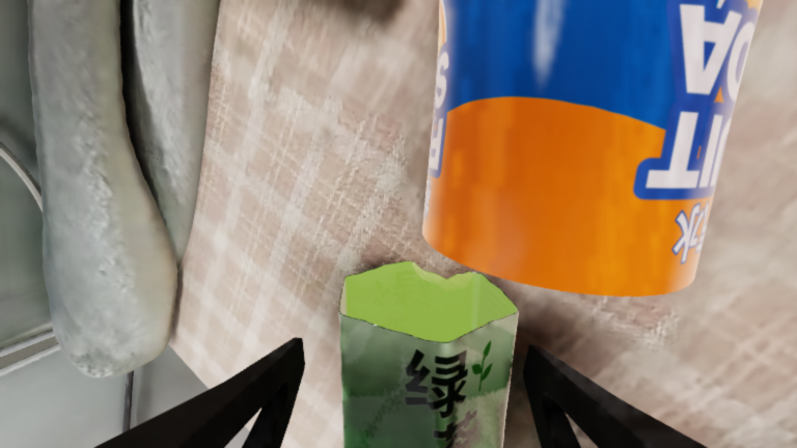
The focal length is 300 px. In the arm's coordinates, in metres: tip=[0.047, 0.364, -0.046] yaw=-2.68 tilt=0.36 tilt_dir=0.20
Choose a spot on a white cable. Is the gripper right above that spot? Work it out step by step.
White cable: at (20, 171)
Going straight down, the gripper lands at: (437, 310)
Offset right in the picture ≈ -0.205 m
Offset up in the picture ≈ 0.055 m
Picture right, in the arm's axes = (cos(yaw), sin(yaw)) = (cos(-2.68), sin(-2.68)) = (-0.895, -0.445)
Picture up, in the arm's axes = (-sin(yaw), cos(yaw)) = (0.445, -0.895)
Move = offset right × picture right + offset up × picture up = -0.205 × (-0.895, -0.445) + 0.055 × (0.445, -0.895) = (0.208, 0.042) m
Goal = tip + move = (0.047, 0.364) + (0.208, 0.042) = (0.255, 0.406) m
Length of the move = √(0.208² + 0.042²) = 0.212 m
Lined up (within 0.02 m)? 0.212 ≥ 0.02, so no
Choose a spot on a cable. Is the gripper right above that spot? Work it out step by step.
Cable: at (127, 423)
Going straight down, the gripper lands at: (437, 310)
Offset right in the picture ≈ -0.234 m
Offset up in the picture ≈ -0.144 m
Picture right, in the arm's axes = (cos(yaw), sin(yaw)) = (cos(-2.68), sin(-2.68)) = (-0.895, -0.445)
Picture up, in the arm's axes = (-sin(yaw), cos(yaw)) = (0.445, -0.895)
Move = offset right × picture right + offset up × picture up = -0.234 × (-0.895, -0.445) + (-0.144) × (0.445, -0.895) = (0.145, 0.233) m
Goal = tip + move = (0.047, 0.364) + (0.145, 0.233) = (0.192, 0.597) m
Length of the move = √(0.145² + 0.233²) = 0.274 m
Lined up (within 0.02 m)? 0.274 ≥ 0.02, so no
